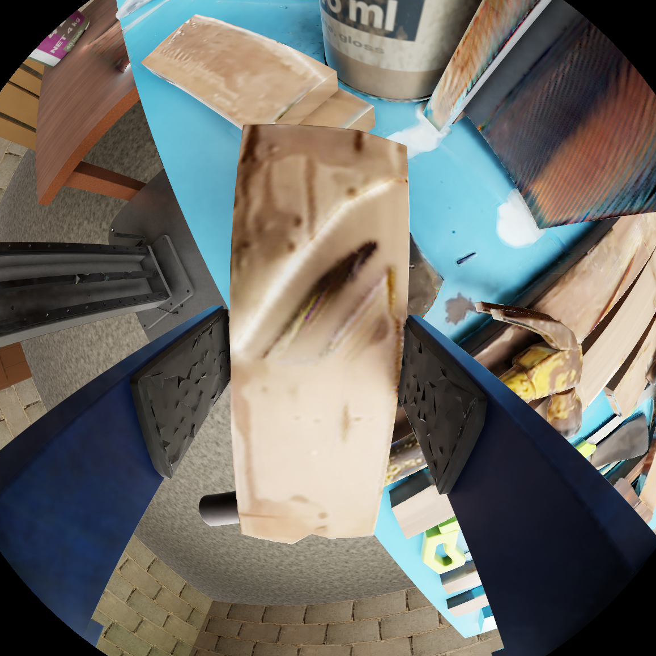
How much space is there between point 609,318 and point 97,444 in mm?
309

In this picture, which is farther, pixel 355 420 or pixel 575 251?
pixel 575 251

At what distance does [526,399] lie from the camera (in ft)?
0.444

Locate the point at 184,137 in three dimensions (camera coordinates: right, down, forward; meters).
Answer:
(-0.115, -0.151, 0.162)

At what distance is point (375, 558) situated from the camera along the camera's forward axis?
3.914 ft

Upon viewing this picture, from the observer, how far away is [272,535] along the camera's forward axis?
8.5 centimetres

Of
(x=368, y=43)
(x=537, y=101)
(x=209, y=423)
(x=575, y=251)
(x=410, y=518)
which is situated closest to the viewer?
(x=537, y=101)

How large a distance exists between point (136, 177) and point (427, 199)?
1309 mm

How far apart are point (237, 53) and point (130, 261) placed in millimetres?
544

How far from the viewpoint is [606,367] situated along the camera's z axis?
0.156 metres

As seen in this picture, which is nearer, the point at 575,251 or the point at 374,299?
the point at 374,299

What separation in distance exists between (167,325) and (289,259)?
66.0 centimetres

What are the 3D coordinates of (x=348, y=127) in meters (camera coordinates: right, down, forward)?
(0.013, -0.125, 0.139)

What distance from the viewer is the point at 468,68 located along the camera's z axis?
0.277 ft

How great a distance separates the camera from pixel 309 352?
0.267ft

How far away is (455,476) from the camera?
0.045 m

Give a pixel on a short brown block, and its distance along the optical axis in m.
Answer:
[196,58], 0.110 m

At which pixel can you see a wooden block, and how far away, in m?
(292,268), 0.079 m

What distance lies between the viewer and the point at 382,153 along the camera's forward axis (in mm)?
79
